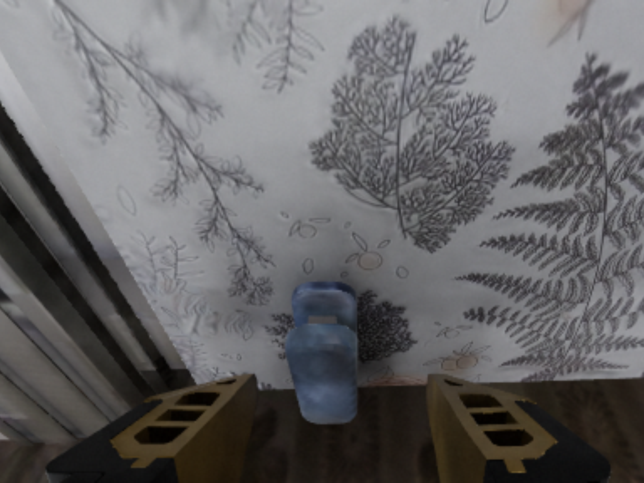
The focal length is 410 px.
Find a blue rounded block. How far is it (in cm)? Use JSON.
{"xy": [321, 383], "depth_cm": 15.2}
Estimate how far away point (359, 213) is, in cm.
13.5
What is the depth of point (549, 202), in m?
0.132
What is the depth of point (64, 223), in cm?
16.9
